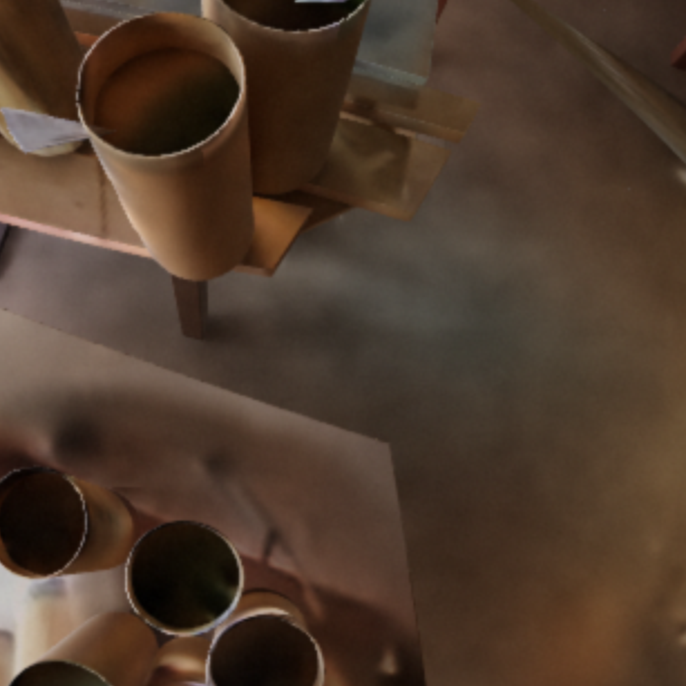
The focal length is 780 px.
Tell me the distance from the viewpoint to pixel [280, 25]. 55.8 centimetres
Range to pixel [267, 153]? 70.8 centimetres
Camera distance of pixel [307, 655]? 77.8 centimetres
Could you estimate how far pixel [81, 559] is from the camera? 75.2 centimetres
